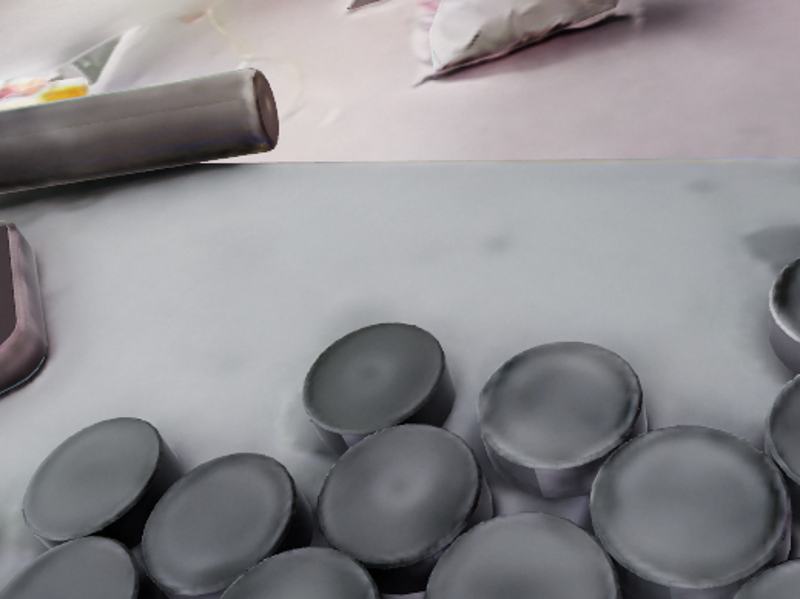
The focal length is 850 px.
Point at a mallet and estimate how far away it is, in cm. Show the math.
Location: (99, 123)
Opposite edges: (99, 92), (112, 175)
Size in the image = √((112 − 99)² + (175 − 92)²) = 84 px
True size ≈ 2.9 cm
Depth = focal length × true size ÷ size in the image = 850 × 2.9 ÷ 84 = 29.3 cm
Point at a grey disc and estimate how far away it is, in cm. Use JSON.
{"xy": [663, 495], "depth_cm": 15.0}
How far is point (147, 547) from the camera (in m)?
0.172
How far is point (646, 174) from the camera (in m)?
0.235
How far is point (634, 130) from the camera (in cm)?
148.3
